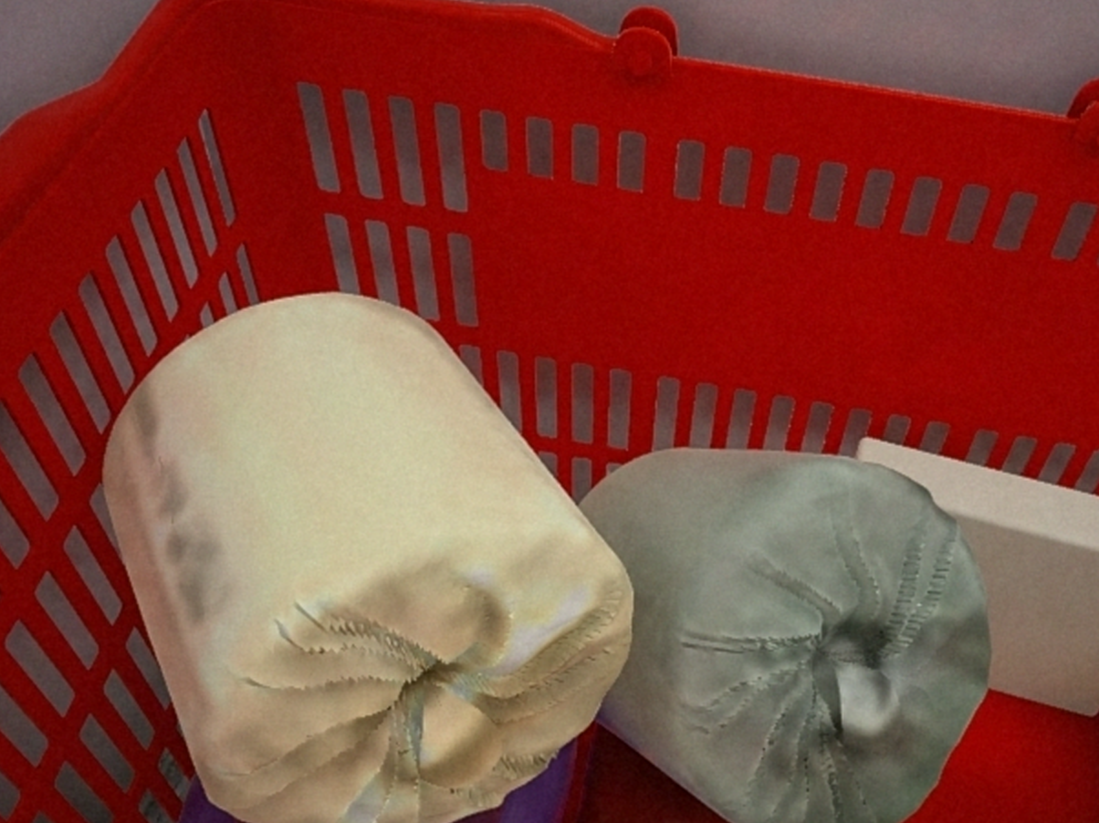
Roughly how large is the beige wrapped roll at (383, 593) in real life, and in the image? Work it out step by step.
Real size ≈ 14.0 cm
Edges: (281, 299), (462, 817)
Size in the image = √((462 - 281)² + (817 - 299)²) = 549 px
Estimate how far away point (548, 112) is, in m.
0.386
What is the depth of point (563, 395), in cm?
46.6
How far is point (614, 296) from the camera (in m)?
0.431
